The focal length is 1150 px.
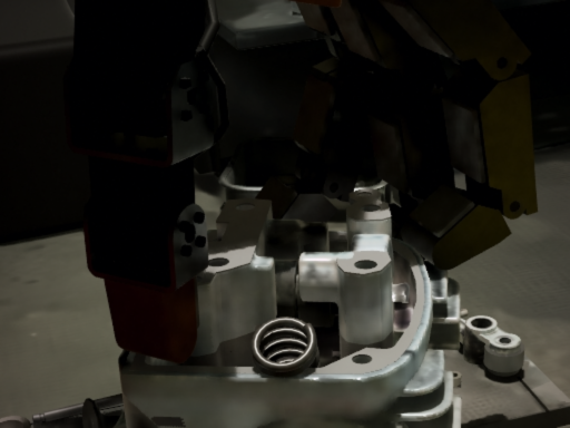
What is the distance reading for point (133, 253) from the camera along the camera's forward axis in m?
0.37

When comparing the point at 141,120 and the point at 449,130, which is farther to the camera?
the point at 449,130

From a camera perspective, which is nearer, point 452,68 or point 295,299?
point 295,299

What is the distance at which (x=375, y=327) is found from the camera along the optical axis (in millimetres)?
410

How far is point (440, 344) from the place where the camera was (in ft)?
1.54

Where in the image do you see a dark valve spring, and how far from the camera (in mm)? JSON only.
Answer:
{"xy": [257, 348], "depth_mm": 394}

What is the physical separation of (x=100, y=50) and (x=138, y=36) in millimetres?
15

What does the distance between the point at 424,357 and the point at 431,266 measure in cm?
7.8

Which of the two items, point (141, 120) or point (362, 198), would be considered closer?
point (141, 120)

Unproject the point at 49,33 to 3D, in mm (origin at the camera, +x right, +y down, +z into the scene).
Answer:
(-311, -237, 1513)

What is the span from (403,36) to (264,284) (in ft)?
0.43

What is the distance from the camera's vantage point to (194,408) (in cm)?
40.2

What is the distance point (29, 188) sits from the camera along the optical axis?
1.53 meters

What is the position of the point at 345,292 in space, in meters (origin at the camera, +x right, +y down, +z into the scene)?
(0.022, 0.028, 0.406)

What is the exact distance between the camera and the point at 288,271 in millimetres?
439

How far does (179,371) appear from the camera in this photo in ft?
1.30

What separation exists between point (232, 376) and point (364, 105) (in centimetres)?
18.0

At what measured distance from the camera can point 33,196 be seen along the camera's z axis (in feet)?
5.04
